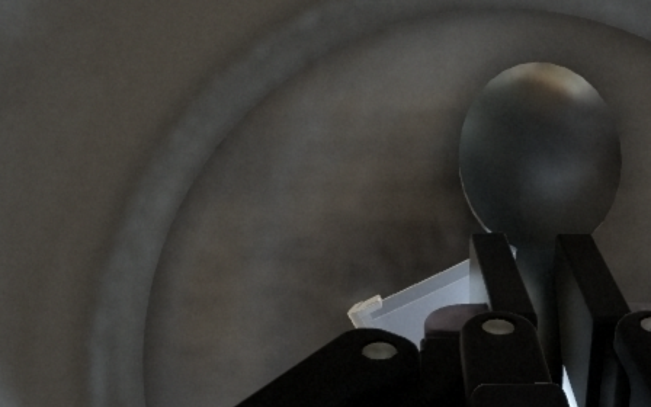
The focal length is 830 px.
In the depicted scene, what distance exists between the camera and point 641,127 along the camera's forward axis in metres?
0.20

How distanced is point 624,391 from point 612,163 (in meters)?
0.07

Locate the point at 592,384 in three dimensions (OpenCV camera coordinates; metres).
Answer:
(0.044, 0.030, 0.133)

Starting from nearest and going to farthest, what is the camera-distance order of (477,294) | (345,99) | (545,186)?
(477,294), (545,186), (345,99)

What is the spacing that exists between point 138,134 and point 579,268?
0.330 feet

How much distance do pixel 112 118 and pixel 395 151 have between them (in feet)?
0.24

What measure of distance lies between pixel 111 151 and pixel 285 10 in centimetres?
5.2

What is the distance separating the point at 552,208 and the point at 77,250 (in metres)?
0.10

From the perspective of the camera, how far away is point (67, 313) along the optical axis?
7.51 inches

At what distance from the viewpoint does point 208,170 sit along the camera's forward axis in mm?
213

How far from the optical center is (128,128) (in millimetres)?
180

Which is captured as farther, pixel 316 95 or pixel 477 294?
pixel 316 95

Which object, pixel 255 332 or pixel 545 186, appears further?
pixel 255 332

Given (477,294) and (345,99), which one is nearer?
(477,294)

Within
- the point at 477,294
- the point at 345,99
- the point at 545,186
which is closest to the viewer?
the point at 477,294

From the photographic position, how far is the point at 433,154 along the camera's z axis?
0.21 meters

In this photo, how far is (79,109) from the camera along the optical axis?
15.1cm

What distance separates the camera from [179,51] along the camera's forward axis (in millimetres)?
172

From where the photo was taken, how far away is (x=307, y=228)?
0.21m

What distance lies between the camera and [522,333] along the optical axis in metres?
0.12

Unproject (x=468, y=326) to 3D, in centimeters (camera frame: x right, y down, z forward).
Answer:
(2.2, 1.9, 12.3)

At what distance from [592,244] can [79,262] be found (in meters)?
0.11

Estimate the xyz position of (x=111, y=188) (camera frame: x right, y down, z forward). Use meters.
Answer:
(-0.048, -0.003, 0.192)
